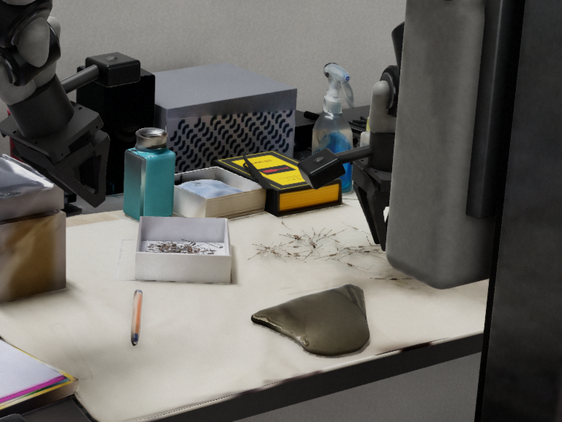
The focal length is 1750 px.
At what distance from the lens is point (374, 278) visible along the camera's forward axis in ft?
6.75

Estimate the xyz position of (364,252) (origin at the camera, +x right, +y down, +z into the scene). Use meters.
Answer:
(0.103, 0.051, 2.141)

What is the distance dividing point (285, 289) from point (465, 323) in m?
0.21

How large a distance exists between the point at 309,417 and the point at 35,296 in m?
1.10

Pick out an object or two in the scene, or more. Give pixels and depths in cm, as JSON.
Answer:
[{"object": "silver zip bag", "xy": [17, 177], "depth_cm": 191.3}, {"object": "clear spray bottle", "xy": [336, 137], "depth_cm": 231.9}, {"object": "teal dispenser bottle", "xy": [145, 169], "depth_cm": 216.5}]

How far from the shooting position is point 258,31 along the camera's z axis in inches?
104.52

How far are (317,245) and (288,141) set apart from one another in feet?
1.11

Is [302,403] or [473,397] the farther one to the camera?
[473,397]

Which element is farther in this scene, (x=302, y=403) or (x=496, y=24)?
(x=302, y=403)

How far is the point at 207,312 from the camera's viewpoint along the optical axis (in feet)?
6.33

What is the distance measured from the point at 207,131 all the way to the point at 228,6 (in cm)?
32.0

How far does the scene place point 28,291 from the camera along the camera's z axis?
6.349 ft

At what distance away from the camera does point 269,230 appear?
2196mm

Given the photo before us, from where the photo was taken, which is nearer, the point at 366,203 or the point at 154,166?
the point at 366,203

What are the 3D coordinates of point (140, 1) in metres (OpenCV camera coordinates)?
(-0.201, -0.300, 2.512)

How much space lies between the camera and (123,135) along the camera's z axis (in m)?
2.28

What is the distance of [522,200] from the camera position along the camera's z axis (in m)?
1.60

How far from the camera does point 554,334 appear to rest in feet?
5.24
